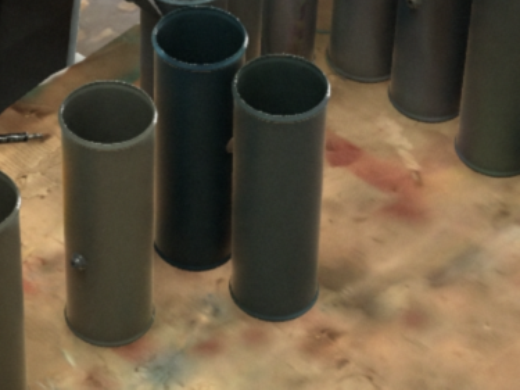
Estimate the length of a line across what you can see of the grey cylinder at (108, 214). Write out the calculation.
True size ≈ 8.2 cm
Endpoints: (64, 214), (153, 214)
Size in pixels = 153 - 64 = 89 px
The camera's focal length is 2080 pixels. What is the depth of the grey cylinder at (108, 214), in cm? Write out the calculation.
Distance = focal length · true size / size in pixels = 2080 · 8.2 / 89 = 191.6 cm
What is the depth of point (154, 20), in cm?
200.2
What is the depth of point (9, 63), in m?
2.81
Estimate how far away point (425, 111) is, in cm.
222.4
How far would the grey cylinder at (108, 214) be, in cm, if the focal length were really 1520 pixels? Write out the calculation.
Distance = focal length · true size / size in pixels = 1520 · 8.2 / 89 = 140.0 cm
